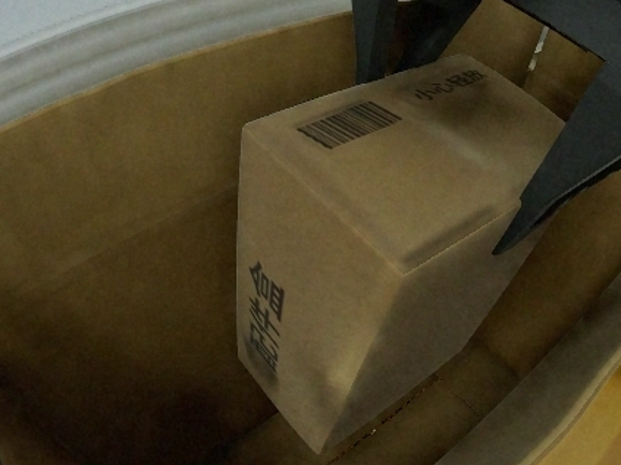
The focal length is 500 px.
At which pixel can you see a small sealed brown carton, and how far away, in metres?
(317, 323), 0.165 metres

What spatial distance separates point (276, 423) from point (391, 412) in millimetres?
100

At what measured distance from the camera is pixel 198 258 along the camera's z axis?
207 mm

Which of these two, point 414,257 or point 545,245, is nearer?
point 414,257

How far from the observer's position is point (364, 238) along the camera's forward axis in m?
0.124

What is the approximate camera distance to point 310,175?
138mm

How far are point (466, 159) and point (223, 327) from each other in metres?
0.161

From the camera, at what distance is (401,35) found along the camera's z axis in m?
0.198

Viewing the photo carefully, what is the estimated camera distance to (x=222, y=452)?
0.371 meters

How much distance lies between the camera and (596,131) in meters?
0.109

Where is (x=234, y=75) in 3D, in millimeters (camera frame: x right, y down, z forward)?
(-25, -53, 159)

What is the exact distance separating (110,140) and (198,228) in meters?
0.061

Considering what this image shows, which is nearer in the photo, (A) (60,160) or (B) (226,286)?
(A) (60,160)

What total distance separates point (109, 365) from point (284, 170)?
0.134m

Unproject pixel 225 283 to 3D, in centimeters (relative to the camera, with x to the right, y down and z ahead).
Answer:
(-4.1, 2.4, 23.2)

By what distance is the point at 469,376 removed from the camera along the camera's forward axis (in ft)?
1.410

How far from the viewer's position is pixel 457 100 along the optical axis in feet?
0.567

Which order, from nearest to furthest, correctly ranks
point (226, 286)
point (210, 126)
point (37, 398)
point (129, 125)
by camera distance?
1. point (129, 125)
2. point (210, 126)
3. point (37, 398)
4. point (226, 286)
